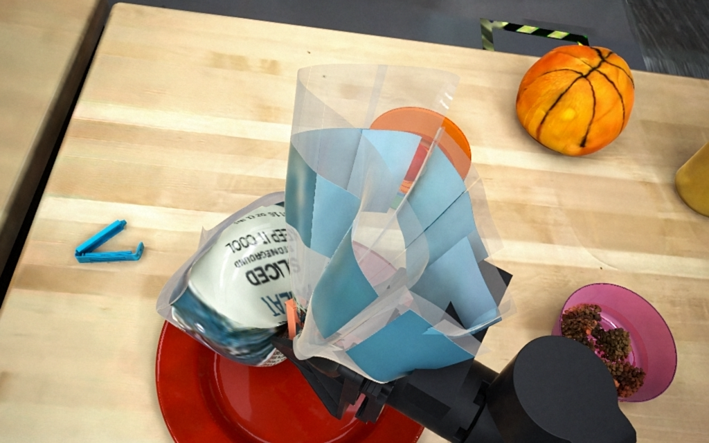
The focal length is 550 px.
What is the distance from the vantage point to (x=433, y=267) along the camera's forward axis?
1.055 ft

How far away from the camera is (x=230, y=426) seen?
0.485 meters

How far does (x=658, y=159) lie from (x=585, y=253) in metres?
0.199

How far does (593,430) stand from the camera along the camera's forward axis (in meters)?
0.281

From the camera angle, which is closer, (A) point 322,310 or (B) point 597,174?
(A) point 322,310

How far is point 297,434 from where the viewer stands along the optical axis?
493 mm

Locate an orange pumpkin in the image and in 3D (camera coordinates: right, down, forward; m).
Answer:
(554, 97), at (0.232, -0.143, 0.635)

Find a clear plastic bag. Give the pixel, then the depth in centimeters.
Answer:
(395, 243), 24.6 centimeters

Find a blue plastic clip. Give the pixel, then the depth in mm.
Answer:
(99, 240), 559 mm

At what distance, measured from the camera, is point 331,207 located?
303mm

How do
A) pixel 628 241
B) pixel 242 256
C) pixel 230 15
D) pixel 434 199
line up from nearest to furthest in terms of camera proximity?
pixel 434 199 < pixel 242 256 < pixel 628 241 < pixel 230 15

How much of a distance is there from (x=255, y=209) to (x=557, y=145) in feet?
1.344

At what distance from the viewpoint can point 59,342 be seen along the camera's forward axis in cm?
50.7

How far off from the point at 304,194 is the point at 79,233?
355mm

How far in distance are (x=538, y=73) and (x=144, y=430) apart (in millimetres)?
570

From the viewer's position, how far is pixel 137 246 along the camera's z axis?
564mm

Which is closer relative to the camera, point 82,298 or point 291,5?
point 82,298

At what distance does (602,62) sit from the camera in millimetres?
638

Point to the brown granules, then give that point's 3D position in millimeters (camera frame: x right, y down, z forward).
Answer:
(613, 345), at (260, 124, 548)

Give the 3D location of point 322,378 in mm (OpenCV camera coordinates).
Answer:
(-24, 115, 403)

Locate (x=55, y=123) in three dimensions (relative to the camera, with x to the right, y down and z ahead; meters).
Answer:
(-0.352, -0.116, 0.646)
